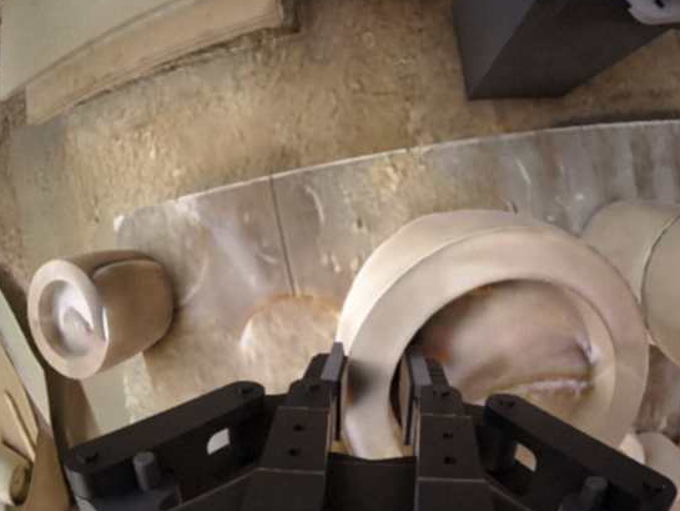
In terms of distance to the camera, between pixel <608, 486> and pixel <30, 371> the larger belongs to pixel <30, 371>.
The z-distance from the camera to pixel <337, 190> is 43.1cm.
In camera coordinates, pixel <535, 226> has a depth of 12.8cm.
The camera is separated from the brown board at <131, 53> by 26.3cm.
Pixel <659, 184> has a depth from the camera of 37.6cm.
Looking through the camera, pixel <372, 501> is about 6.5cm away.
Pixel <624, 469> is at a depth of 6.4cm.
